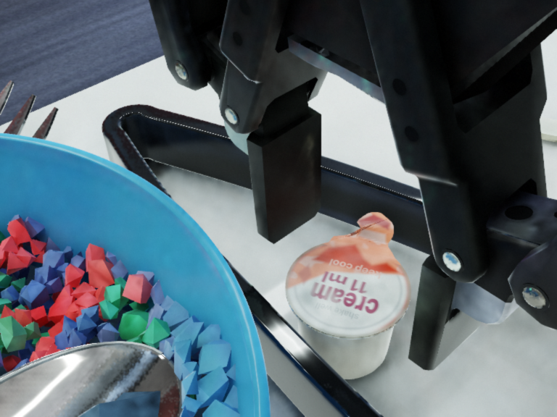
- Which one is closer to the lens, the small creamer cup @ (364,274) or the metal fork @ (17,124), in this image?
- Of the small creamer cup @ (364,274) and the metal fork @ (17,124), the one in front from the camera's view is the small creamer cup.
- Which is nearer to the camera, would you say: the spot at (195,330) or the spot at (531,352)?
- Between the spot at (195,330) and the spot at (531,352), the one that comes first in depth is the spot at (195,330).
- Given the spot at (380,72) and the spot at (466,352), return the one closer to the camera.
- Of the spot at (380,72) and the spot at (466,352), nearest the camera position is the spot at (380,72).
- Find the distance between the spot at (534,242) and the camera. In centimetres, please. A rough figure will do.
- The camera sees the spot at (534,242) at a depth of 12 cm.
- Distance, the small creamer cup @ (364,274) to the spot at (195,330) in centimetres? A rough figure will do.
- The segment joining the small creamer cup @ (364,274) and the spot at (195,330) has a length of 6 cm.
